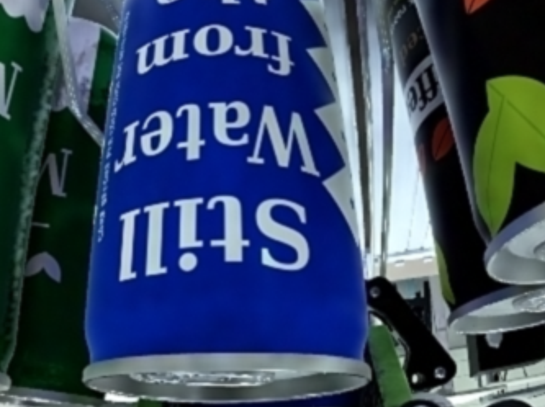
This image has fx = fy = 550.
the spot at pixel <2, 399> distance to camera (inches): 6
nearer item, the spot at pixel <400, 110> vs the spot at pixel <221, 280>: spot at pixel <221, 280>
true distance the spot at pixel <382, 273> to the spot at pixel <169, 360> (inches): 7
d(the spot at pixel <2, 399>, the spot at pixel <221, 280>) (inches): 5
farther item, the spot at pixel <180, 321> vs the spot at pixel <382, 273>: spot at pixel <382, 273>
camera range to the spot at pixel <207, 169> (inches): 3
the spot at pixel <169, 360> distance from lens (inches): 3
